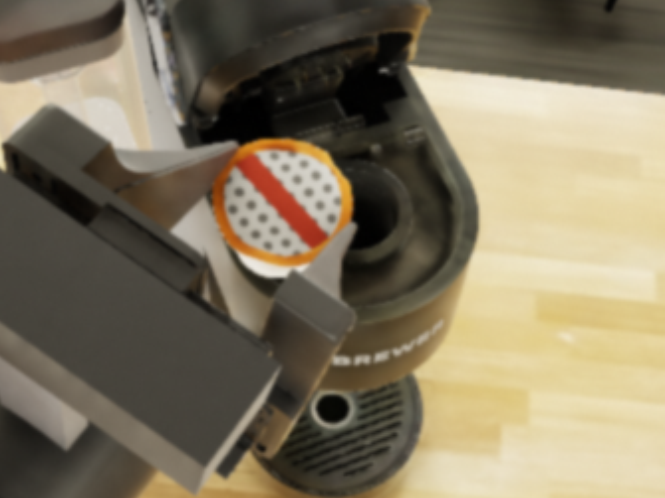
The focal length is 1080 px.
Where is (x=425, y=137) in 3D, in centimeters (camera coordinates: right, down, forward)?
(4.6, -5.4, 52.3)

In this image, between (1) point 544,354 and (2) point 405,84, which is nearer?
(2) point 405,84

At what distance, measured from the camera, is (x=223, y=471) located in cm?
33.3

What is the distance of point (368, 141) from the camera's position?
1.704 feet

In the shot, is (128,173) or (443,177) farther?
(443,177)

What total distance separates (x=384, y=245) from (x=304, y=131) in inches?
2.75

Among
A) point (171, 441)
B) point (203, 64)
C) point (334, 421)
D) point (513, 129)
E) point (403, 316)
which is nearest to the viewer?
point (171, 441)

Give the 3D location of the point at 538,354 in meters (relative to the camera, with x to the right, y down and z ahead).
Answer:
(0.148, 0.075, 0.766)

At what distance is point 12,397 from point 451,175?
294 millimetres

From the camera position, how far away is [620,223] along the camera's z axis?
825 mm

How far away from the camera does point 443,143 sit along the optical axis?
1.702 feet

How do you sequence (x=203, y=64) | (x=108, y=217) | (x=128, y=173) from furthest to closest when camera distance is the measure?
(x=203, y=64) > (x=128, y=173) > (x=108, y=217)

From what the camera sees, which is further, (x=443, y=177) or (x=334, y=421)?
(x=334, y=421)

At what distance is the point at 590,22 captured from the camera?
1921 millimetres

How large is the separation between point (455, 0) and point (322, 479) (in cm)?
140.5

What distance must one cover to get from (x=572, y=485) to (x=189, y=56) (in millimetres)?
419

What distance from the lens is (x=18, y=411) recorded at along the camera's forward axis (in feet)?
0.87

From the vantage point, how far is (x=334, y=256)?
34.8 cm

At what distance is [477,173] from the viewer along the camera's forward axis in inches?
33.24

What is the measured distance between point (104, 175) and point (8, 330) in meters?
0.09

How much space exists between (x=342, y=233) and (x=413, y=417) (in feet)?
1.18

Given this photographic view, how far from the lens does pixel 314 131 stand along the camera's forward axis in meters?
0.51

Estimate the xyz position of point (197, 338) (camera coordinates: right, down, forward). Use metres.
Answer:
(-0.026, 0.017, 0.212)
